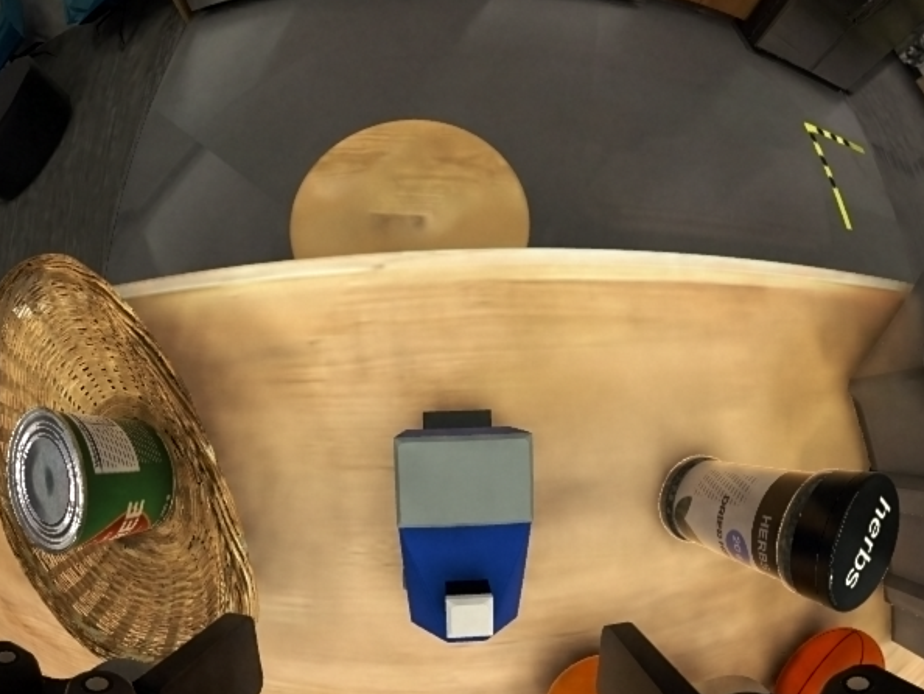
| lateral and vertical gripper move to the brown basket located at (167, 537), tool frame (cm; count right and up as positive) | [-15.9, -1.7] |
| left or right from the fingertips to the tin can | left |
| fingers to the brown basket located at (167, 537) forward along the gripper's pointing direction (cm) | 10.8 |
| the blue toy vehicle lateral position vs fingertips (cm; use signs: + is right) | 0.8 |
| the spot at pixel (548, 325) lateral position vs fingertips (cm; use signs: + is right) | 5.6 |
